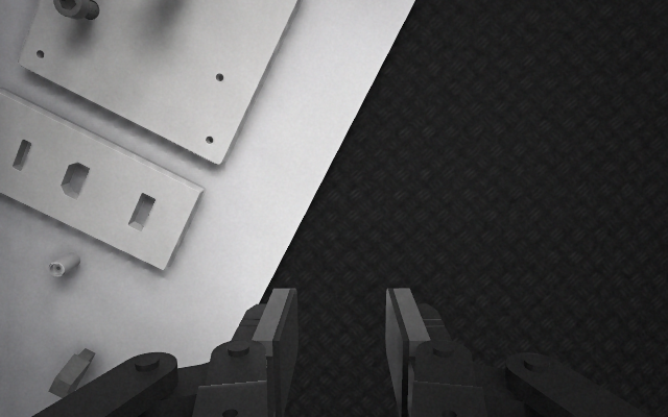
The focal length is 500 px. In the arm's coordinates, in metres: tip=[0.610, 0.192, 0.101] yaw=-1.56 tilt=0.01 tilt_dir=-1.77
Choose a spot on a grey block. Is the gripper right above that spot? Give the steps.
Grey block: at (72, 375)
Spot straight below the gripper: (341, 223)
Offset right in the picture ≈ -0.143 m
Offset up in the picture ≈ -0.075 m
Picture right, in the arm's axes = (cos(yaw), sin(yaw)) = (cos(-1.56), sin(-1.56)) = (0.011, -1.000)
Picture up, in the arm's axes = (-sin(yaw), cos(yaw)) = (1.000, 0.011)
Move = offset right × picture right + offset up × picture up = -0.143 × (0.011, -1.000) + (-0.075) × (1.000, 0.011) = (-0.077, 0.142) m
Goal = tip + move = (0.610, 0.192) + (-0.077, 0.142) = (0.533, 0.334) m
Distance to move = √((-0.077)² + 0.142²) = 0.162 m
Lined up (within 0.02 m)? 0.162 ≥ 0.02, so no
